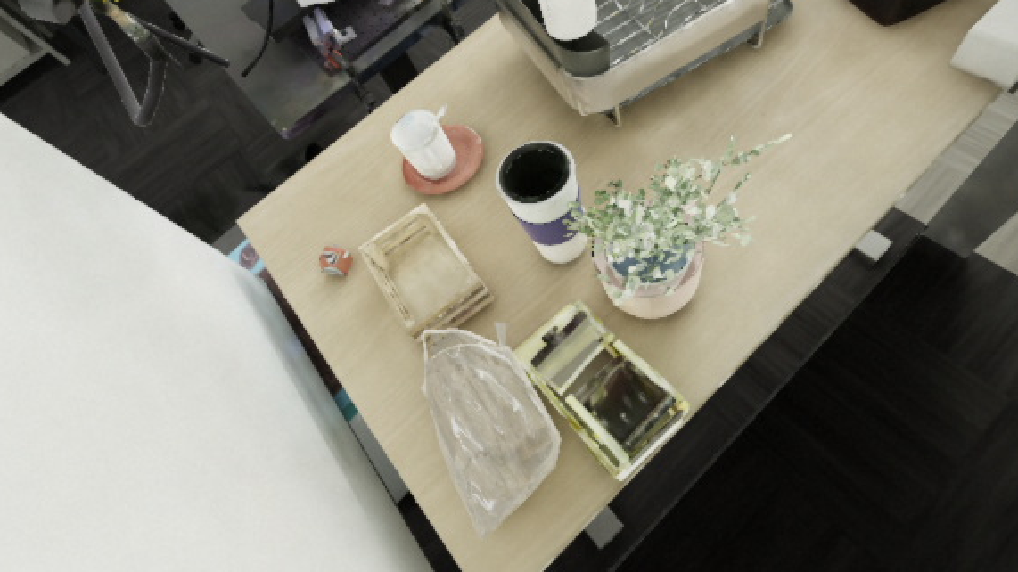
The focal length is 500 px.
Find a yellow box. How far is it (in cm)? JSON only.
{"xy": [621, 410], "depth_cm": 47.3}
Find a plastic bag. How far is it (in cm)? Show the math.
Location: (494, 423)
Endpoints: (447, 329), (525, 500)
Apparent size = sqrt((525 - 447)^2 + (500 - 329)^2) = 188 px
True size: about 19.4 cm
Distance = focal length * true size / apparent size = 500 * 19.4 / 188 = 51.6 cm
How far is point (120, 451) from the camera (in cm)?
37.9
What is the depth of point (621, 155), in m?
0.733
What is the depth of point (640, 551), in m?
1.176
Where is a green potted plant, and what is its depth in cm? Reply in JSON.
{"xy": [648, 236], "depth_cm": 45.9}
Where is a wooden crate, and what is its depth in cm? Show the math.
Location: (435, 302)
Endpoints: (387, 228), (457, 326)
Apparent size = sqrt((457 - 387)^2 + (326 - 228)^2) = 120 px
True size: about 16.9 cm
Distance = focal length * true size / apparent size = 500 * 16.9 / 120 = 70.4 cm
